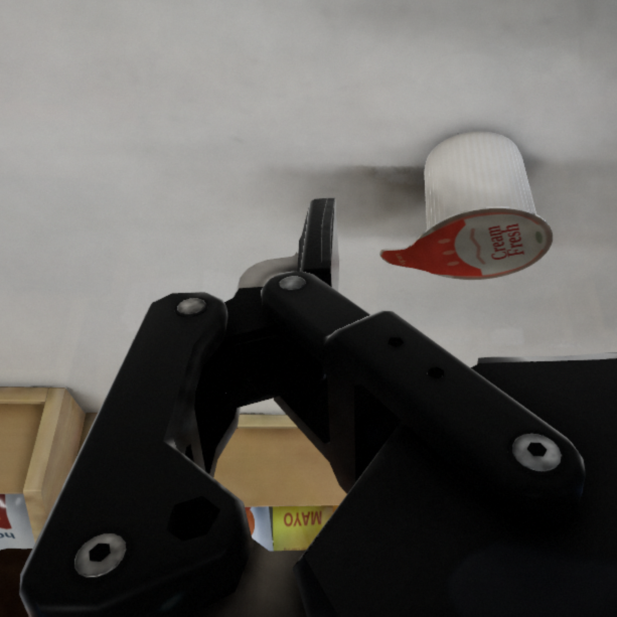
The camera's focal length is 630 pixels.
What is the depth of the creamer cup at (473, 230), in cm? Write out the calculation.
True span ≈ 4.0 cm
Edge pixels: (450, 277), (516, 147)
Apparent span = √((516 − 450)² + (277 − 147)²) = 146 px
Distance = focal length × true span ÷ apparent span = 630 × 4.0 ÷ 146 = 17.3 cm
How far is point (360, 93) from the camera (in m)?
0.16
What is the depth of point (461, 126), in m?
0.17
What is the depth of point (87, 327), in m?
0.26
